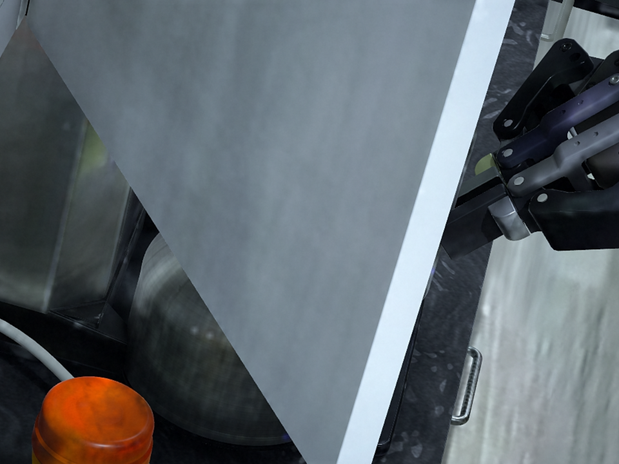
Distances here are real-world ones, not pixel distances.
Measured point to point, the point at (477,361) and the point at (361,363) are 1.2 meters apart.
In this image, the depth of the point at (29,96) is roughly 2.0 meters.
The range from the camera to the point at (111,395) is 1.8 meters.
